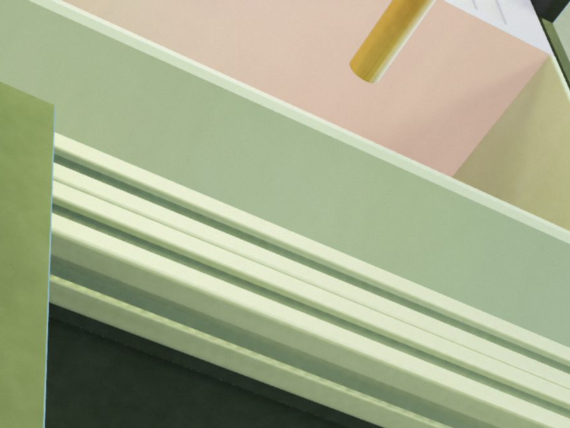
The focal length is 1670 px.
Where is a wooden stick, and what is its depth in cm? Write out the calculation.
Location: (378, 58)
Opposite edges: (375, 23), (404, 43)
Size in pixels = √((404 - 375)² + (43 - 23)²) = 35 px
Physical size ≈ 1.5 cm
Depth = focal length × physical size / size in pixels = 1670 × 1.5 / 35 = 71.6 cm
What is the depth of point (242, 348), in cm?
40.9
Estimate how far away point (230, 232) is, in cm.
42.7
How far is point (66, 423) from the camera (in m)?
0.754
